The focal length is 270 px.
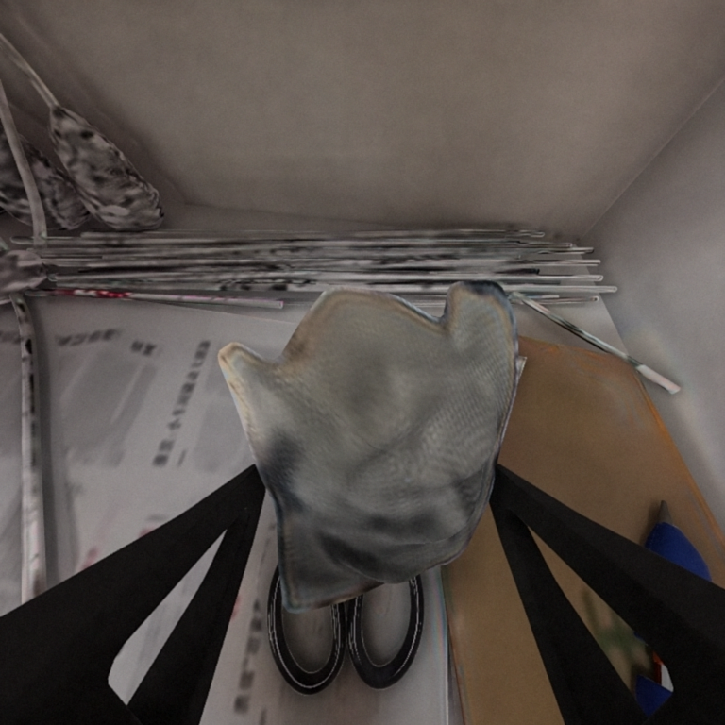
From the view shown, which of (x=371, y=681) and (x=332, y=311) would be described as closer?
(x=332, y=311)

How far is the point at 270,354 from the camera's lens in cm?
24.0

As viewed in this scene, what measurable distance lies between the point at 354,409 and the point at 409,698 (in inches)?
6.88

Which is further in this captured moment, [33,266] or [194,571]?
[33,266]

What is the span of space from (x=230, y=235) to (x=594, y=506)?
1.251ft

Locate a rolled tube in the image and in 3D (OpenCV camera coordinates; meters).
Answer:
(276, 234), at (-0.090, -0.134, 0.287)

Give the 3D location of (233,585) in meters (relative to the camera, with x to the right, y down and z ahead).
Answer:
(-0.039, 0.068, 0.083)

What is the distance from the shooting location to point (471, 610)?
0.504ft

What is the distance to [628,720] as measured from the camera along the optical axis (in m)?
0.061

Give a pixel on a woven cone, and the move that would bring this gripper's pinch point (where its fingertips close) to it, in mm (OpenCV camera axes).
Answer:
(74, 138), offset (-248, -233, 126)

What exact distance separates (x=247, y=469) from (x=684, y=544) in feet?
0.815

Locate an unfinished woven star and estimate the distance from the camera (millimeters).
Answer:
(19, 264), 245 millimeters

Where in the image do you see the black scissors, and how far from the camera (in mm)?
(377, 676), 143 mm

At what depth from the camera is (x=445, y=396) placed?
8.9cm

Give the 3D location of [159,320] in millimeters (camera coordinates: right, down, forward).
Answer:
(-184, -38, 248)

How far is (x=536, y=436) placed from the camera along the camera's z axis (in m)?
0.206

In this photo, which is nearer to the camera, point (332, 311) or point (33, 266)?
point (332, 311)

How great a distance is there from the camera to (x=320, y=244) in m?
0.284

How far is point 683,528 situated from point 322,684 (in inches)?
9.44

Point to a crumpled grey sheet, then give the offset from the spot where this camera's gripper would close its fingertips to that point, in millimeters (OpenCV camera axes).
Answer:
(391, 491), offset (4, -6, -24)

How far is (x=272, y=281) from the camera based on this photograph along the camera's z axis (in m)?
0.275

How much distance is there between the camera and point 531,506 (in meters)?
0.077
